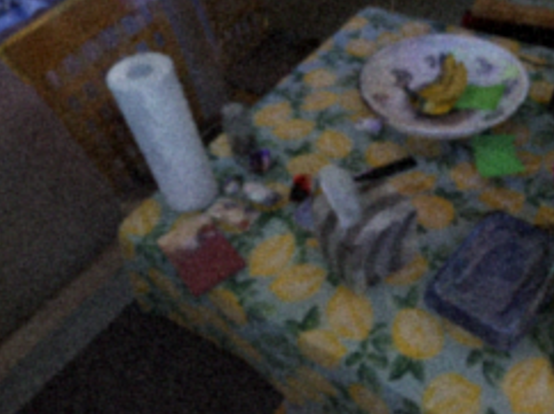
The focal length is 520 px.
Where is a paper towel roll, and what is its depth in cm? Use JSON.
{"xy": [186, 184], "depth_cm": 91.6}
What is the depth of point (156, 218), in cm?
96.8
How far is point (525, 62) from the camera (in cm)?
117.1
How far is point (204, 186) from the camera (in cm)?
94.7
